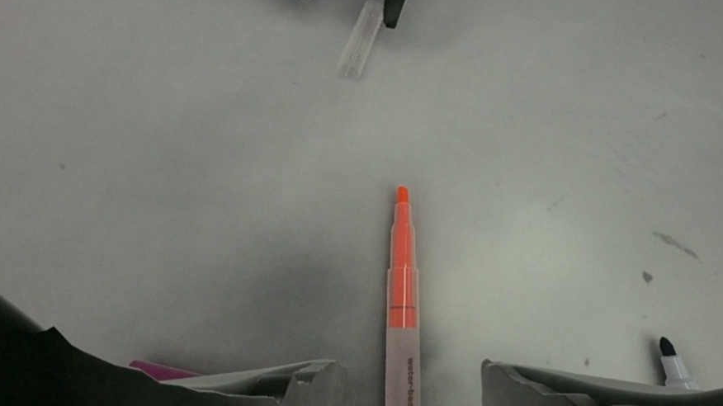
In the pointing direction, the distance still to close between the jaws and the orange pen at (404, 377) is 0.010 m.
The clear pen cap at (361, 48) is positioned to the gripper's left.
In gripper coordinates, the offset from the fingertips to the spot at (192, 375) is 0.062 m to the left, 0.019 m down and 0.011 m forward.
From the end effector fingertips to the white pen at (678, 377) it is 0.081 m.
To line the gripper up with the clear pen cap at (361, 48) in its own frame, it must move 0.067 m up.
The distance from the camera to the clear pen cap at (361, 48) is 0.158 m.
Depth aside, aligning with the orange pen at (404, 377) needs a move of 0.001 m to the left and 0.018 m down.
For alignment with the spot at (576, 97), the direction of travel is right.
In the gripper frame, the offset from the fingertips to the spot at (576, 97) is 0.069 m to the right, 0.048 m up and 0.084 m forward.
